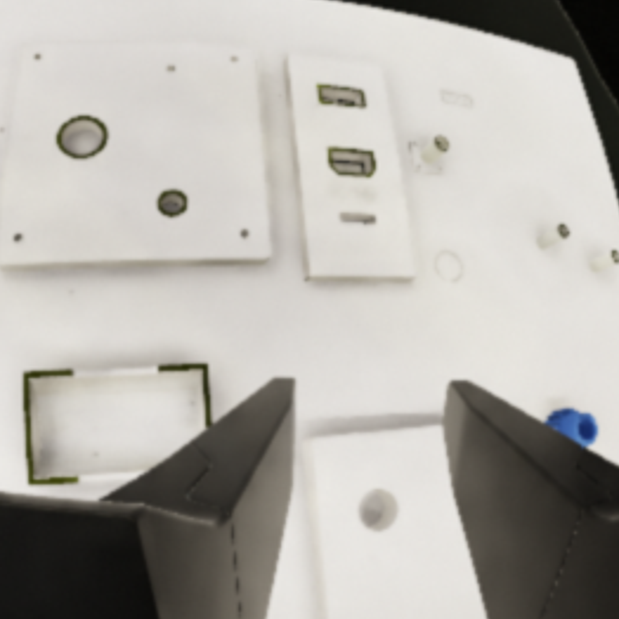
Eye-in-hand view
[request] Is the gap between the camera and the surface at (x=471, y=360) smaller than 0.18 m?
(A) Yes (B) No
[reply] (B) No
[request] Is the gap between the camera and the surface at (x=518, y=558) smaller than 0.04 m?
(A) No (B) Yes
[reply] (A) No
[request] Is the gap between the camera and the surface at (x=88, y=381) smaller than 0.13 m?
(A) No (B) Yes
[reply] (A) No
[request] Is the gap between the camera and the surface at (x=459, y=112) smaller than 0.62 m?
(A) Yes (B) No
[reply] (A) Yes
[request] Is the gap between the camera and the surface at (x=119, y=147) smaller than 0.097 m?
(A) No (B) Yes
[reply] (A) No
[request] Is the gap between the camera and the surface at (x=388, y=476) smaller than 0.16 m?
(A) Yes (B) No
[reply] (B) No
